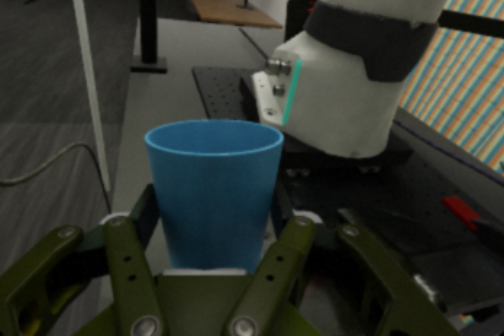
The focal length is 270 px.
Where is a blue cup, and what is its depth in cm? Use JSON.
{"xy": [228, 209], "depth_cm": 12.7}
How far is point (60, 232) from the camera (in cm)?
11.1
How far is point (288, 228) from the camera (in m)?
0.113
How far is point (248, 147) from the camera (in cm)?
18.3
